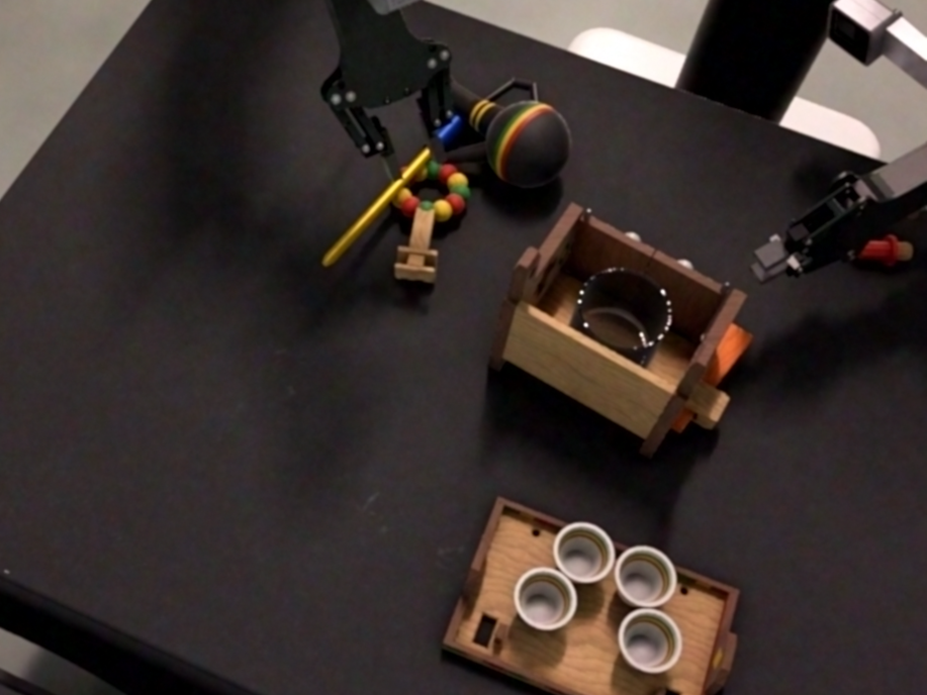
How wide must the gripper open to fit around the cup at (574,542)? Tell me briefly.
That'd be about 0.040m.
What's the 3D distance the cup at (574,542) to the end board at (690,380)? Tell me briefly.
They're about 0.138m apart.
